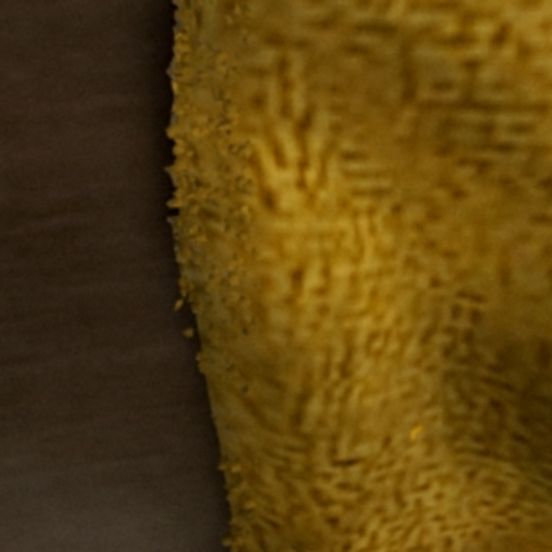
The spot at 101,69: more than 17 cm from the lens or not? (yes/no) No
